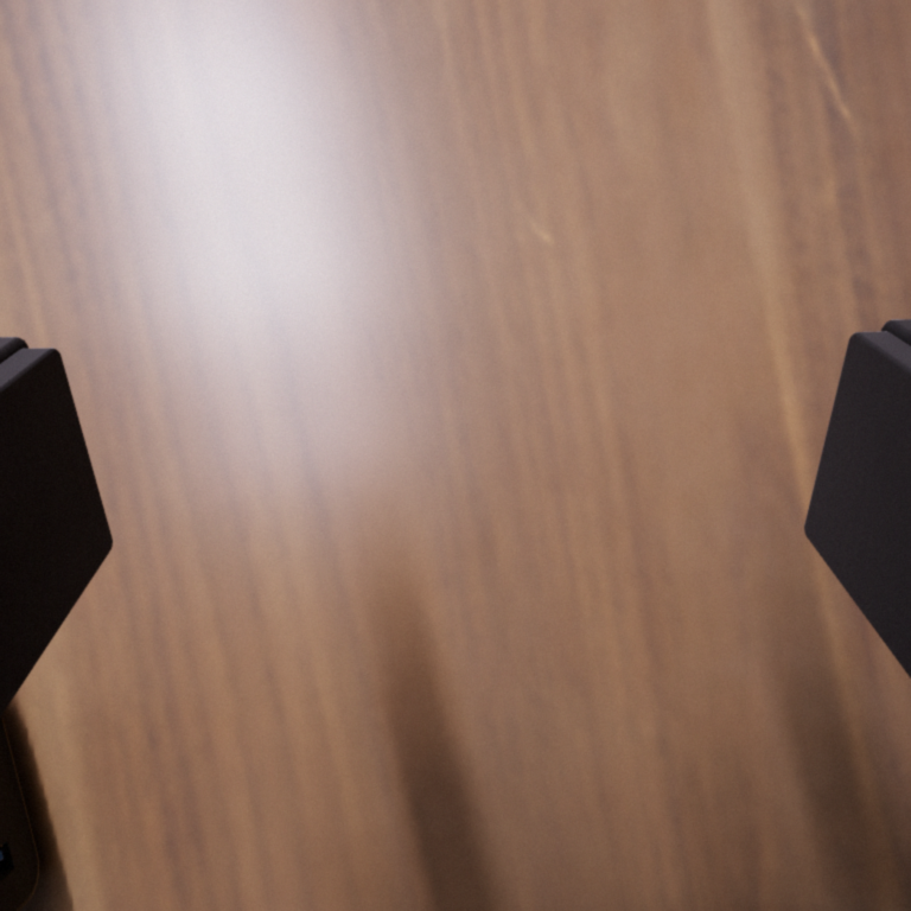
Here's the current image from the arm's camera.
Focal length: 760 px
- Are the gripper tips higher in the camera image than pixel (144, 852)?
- Yes.
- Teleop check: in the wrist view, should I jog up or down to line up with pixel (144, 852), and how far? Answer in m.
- Looks like 0.118 m down.
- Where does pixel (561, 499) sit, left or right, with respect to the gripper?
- I'm going with right.
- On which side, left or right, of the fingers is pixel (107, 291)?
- I'm going with left.
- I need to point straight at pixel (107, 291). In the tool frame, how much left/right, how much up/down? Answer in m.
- Move 0.075 m left and 0.012 m down.
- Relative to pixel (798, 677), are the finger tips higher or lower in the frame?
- The finger tips are higher in the frame.
